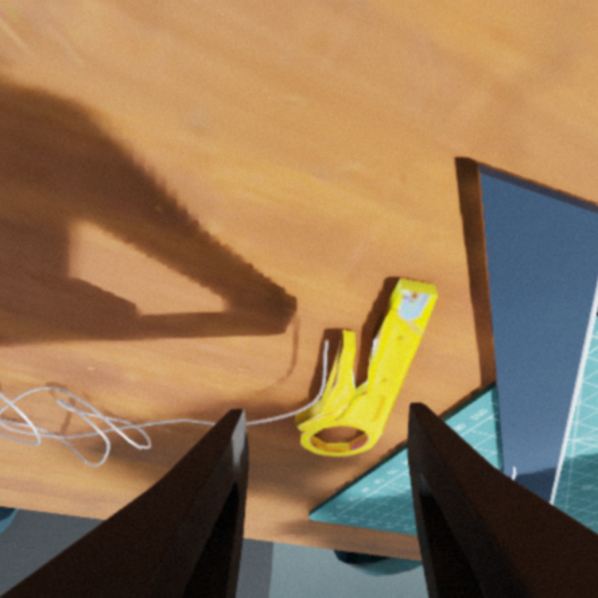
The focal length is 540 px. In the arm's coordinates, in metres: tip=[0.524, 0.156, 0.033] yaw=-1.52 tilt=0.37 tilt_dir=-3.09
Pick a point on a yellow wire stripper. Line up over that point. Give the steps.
Yellow wire stripper: at (391, 334)
Going straight down, the gripper lands at: (326, 344)
Gap right in the image ≈ 0.017 m
Gap up in the image ≈ -0.003 m
Image right, in the arm's axes = (cos(yaw), sin(yaw)) = (cos(-1.52), sin(-1.52)) = (0.051, -0.999)
Image up, in the arm's axes = (-sin(yaw), cos(yaw)) = (0.999, 0.051)
Move = gap right * image right + gap up * image up = 0.017 * (0.051, -0.999) + (-0.003) * (0.999, 0.051) = (-0.002, -0.017) m
Goal = tip + move = (0.524, 0.156) + (-0.002, -0.017) = (0.522, 0.139) m
Length of the move = sqrt((-0.002)^2 + (-0.017)^2) = 0.017 m
Already lined up (within 0.02 m)? 0.017 < 0.02, so yes
